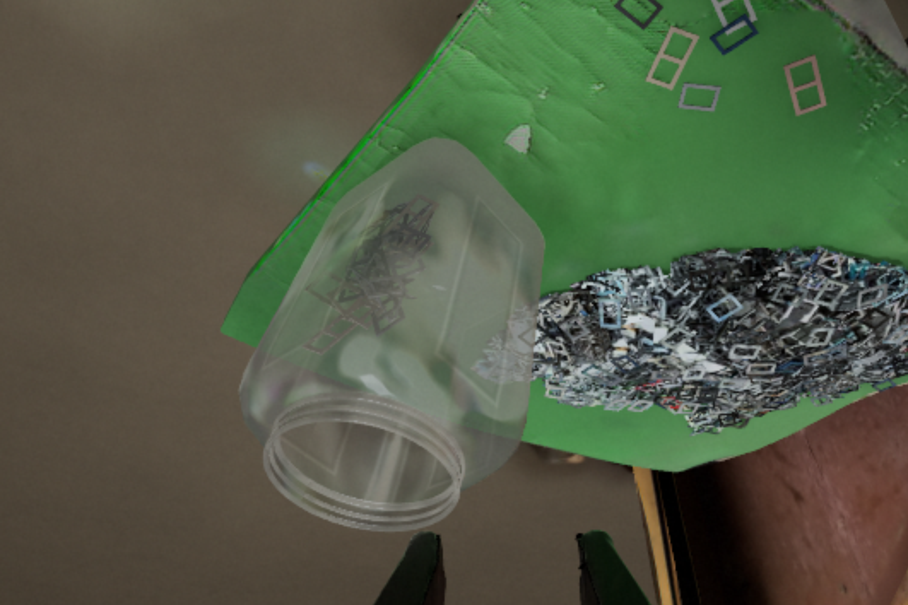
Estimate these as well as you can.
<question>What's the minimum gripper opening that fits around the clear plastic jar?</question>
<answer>Probably around 13.0 cm.</answer>
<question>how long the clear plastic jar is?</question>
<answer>That's around 18.7 cm.</answer>
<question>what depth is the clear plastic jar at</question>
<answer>Close to 25.9 cm.</answer>
